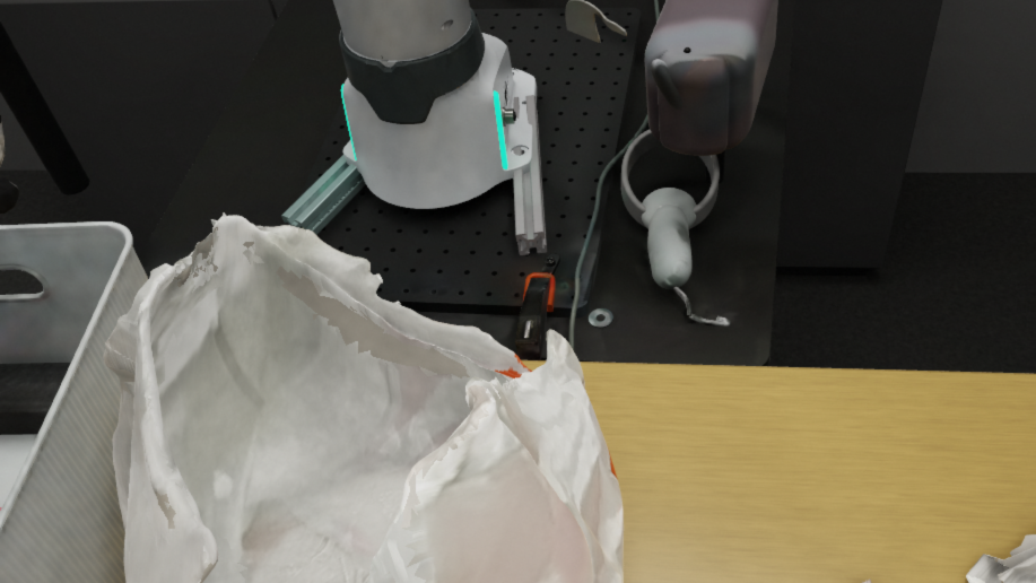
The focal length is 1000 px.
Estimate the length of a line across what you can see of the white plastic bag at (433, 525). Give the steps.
True span ≈ 28.0 cm
Edges: (124, 557), (622, 507)
Span in the image = √((622 - 124)² + (557 - 507)²) = 501 px
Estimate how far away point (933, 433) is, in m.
0.720
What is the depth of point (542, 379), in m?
0.584
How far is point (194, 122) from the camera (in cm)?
206.0
